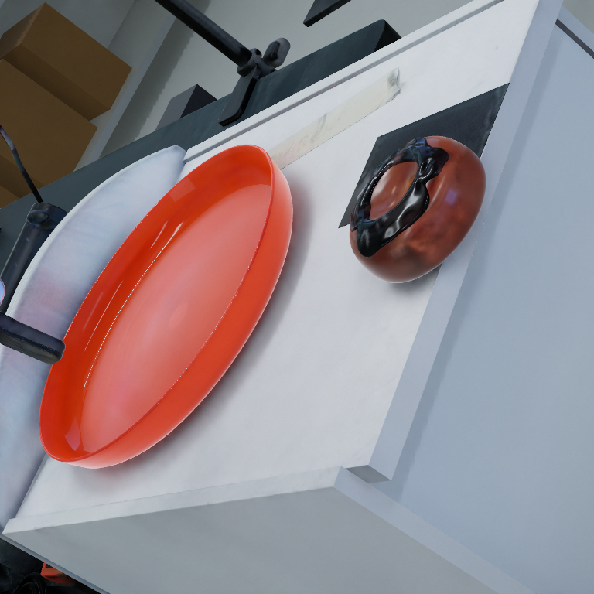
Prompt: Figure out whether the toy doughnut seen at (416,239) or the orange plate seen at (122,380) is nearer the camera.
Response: the toy doughnut

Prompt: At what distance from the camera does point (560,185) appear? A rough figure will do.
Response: 62 centimeters

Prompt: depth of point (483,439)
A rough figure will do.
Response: 57 centimeters

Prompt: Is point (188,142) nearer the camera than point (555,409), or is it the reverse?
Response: point (555,409)

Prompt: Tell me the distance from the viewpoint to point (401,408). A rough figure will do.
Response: 53 centimeters

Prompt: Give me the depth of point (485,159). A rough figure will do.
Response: 58 centimeters

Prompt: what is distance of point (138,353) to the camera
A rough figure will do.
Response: 73 centimeters

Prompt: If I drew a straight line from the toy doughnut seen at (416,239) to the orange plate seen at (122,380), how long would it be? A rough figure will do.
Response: 24 centimeters

